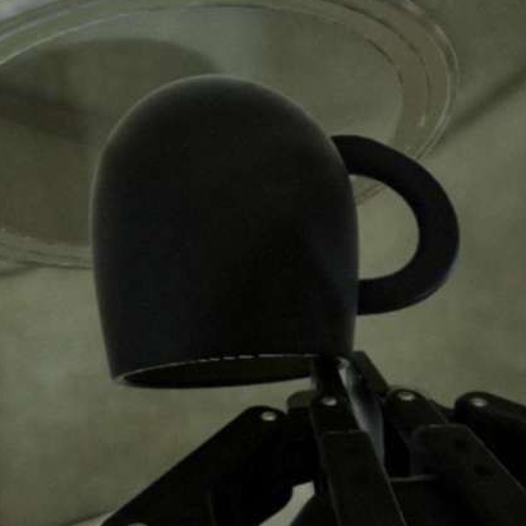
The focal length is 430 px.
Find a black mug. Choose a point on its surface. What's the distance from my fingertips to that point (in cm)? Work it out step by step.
Where the fingertips would meet: at (337, 375), depth ≈ 17.0 cm
Black mug: at (185, 198), depth ≈ 12.4 cm
Forward = object depth − fingertip depth = 12.4 − 17.0 = -4.6 cm
Right of the fingertips ≈ -5.2 cm
Down from the fingertips ≈ -5.8 cm
Distance = √(forward² + right² + down²) = √((-4.6)² + (-5.2)² + (-5.8)²) = 9.0 cm
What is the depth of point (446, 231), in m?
0.161
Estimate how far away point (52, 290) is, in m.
0.376
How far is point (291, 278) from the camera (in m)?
0.126
